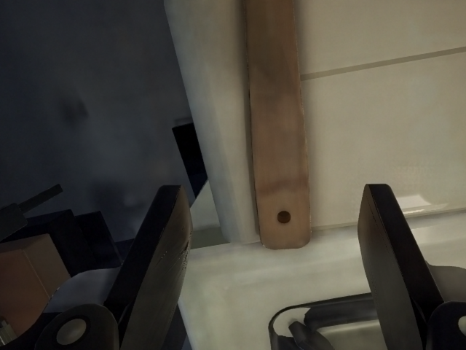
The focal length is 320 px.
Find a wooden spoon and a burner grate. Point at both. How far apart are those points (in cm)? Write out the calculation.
Wooden spoon: pixel (285, 179), depth ≈ 15.6 cm
Burner grate: pixel (333, 309), depth ≈ 18.9 cm
Difference in the image plane ≈ 8.2 cm
Depth difference = 18.9 - 15.6 = 3.3 cm
Distance = sqrt(difference in the image plane^2 + depth difference^2) = sqrt(8.2^2 + 3.3^2) = 8.8 cm
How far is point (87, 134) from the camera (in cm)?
109.2
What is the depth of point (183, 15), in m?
0.14
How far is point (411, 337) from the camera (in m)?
0.06
